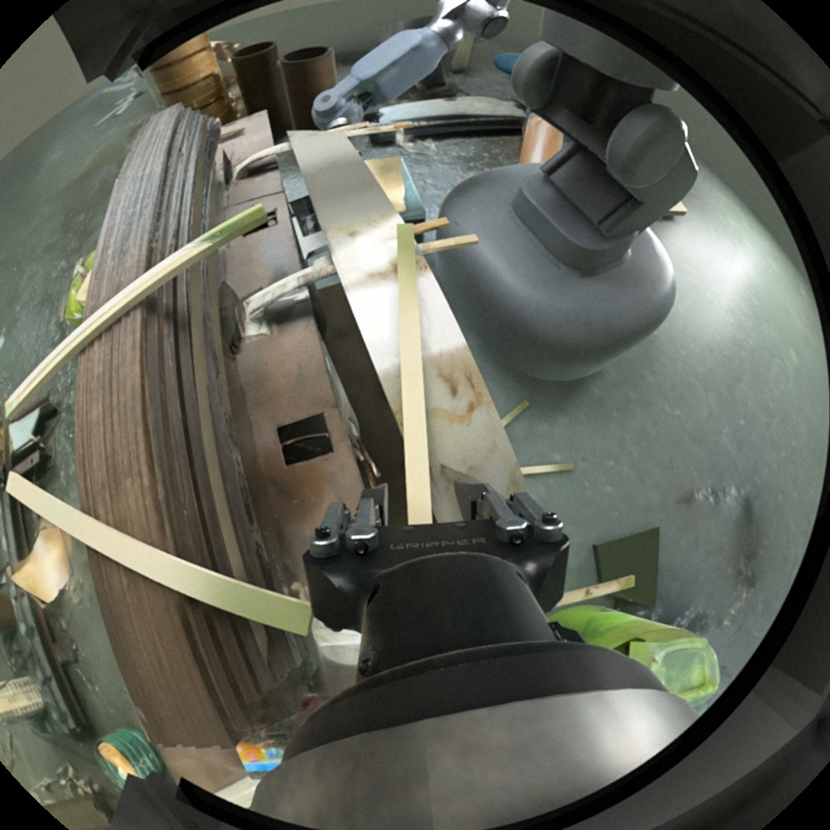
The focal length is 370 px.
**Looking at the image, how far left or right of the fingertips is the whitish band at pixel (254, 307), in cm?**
14.3 cm to the left

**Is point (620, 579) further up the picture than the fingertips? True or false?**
false

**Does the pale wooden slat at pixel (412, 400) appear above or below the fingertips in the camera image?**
above

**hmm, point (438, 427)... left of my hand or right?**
right

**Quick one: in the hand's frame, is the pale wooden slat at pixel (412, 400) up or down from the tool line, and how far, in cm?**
5.4 cm up

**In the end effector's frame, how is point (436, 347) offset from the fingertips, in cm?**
1.3 cm to the right, 9.0 cm up, 3.8 cm forward

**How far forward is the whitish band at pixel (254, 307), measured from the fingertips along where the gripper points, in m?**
about 0.087 m

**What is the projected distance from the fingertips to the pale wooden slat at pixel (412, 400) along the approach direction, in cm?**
about 1.6 cm

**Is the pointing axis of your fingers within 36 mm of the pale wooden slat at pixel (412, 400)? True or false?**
false

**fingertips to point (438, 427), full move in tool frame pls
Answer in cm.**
1.3 cm to the right, 3.5 cm up, 1.8 cm forward

